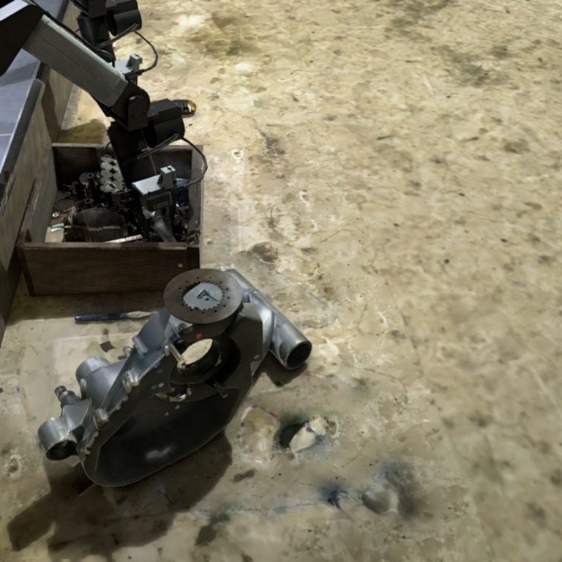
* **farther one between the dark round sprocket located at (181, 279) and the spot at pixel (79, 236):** the spot at pixel (79, 236)
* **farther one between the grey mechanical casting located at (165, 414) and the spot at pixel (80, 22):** the spot at pixel (80, 22)
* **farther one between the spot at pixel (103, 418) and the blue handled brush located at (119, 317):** the blue handled brush located at (119, 317)
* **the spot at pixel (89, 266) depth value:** 112.3 cm
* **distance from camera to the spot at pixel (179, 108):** 114.6 cm
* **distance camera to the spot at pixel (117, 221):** 121.7 cm
